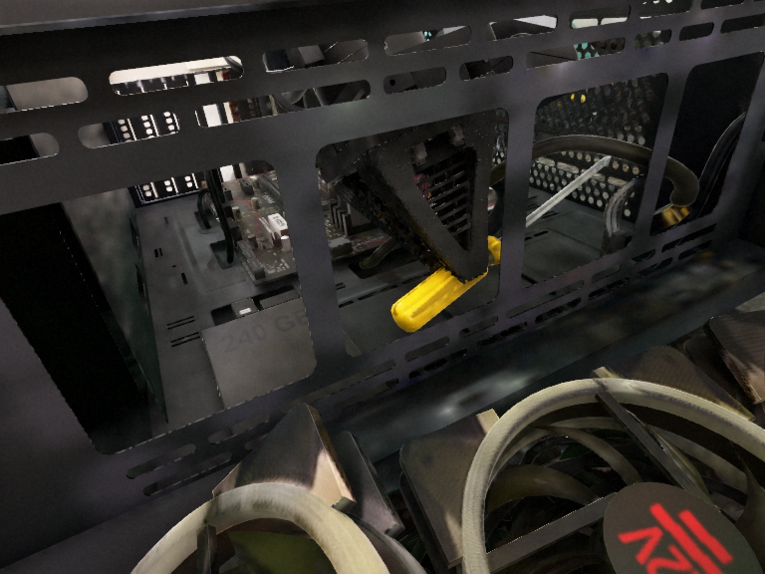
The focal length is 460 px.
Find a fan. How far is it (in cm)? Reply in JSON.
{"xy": [672, 526], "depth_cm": 13.0}
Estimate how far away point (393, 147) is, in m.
0.187
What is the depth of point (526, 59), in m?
0.212
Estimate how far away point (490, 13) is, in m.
0.141
